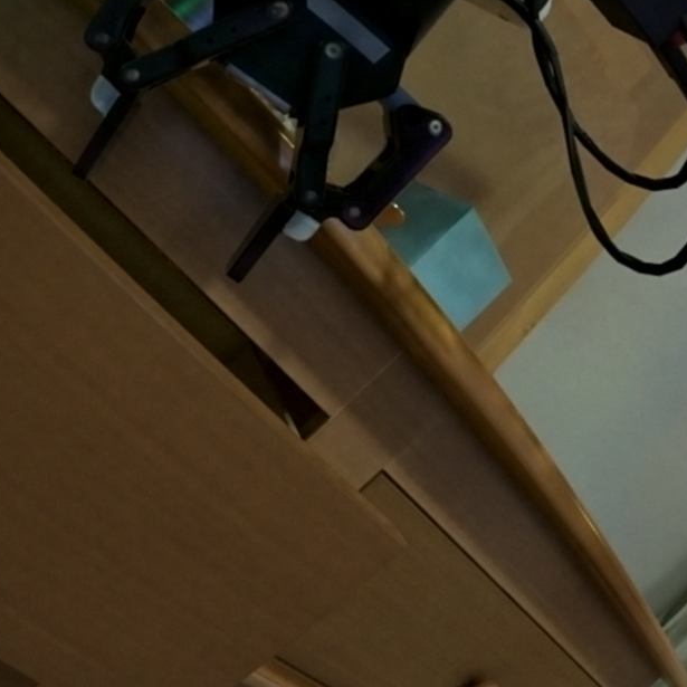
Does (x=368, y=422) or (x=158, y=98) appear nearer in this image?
(x=158, y=98)

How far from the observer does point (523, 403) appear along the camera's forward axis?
38.11 inches

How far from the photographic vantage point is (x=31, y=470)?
18.6 cm

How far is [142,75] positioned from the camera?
19.1 centimetres

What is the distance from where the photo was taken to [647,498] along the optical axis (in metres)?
1.133

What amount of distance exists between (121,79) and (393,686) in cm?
52.0

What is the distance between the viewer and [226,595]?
22.2 cm

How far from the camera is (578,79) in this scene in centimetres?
73.9

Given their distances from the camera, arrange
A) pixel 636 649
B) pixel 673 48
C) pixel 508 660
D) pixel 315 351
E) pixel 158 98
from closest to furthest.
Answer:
pixel 673 48, pixel 158 98, pixel 315 351, pixel 508 660, pixel 636 649

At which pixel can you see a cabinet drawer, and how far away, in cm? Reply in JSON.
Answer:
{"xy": [69, 418], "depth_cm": 18.6}

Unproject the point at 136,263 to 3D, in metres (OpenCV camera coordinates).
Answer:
(-0.194, -0.079, 0.521)

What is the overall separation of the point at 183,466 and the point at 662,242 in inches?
40.42

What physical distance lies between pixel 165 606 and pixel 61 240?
0.497 feet

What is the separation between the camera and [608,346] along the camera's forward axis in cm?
98.6

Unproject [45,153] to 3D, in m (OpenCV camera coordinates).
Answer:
(-0.271, -0.182, 0.470)

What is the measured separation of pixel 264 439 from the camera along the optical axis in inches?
8.21

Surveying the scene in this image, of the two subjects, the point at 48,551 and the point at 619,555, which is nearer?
the point at 48,551

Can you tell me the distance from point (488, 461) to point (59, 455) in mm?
324
